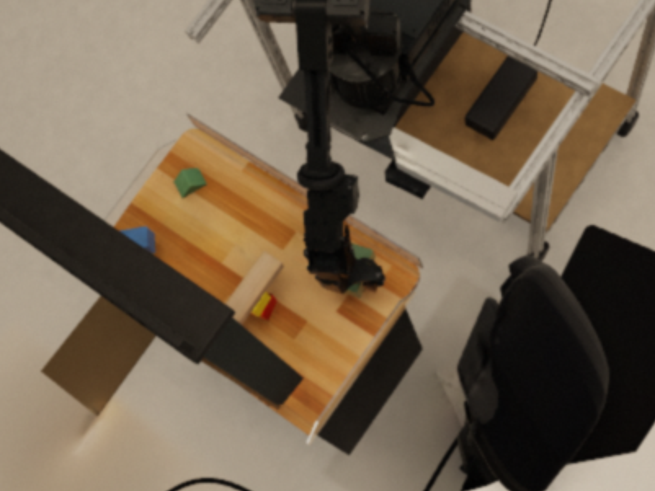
> Distance of the natural wood plank at column 257, row 274 from the lens (feet)? Roughly is fine.
I'd estimate 4 ft.
> Measure how far the spot at column 200, row 165 and the spot at column 499, row 136 are from each other. In feet, please. Roughly is fine.
The distance is about 2 ft.
> Could you estimate how far the spot at column 632, row 353 is from the camera (feet)? Roughly is fine.
It's 4 ft away.
